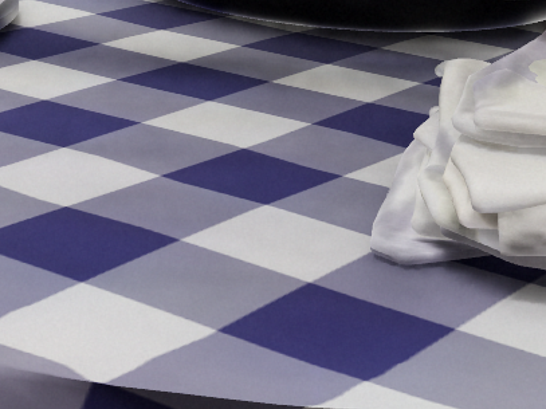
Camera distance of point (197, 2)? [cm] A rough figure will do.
71cm
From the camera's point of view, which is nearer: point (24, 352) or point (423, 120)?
Point (24, 352)
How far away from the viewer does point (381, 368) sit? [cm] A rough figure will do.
36cm
